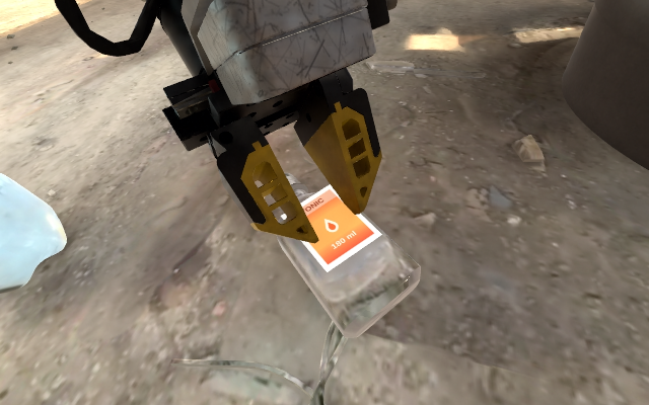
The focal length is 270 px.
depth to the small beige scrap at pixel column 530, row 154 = 0.215 meters
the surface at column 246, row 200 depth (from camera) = 0.126 meters
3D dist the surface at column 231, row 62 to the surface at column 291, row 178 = 0.136 meters
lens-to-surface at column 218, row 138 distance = 0.118 meters
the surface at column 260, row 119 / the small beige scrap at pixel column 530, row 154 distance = 0.214 meters
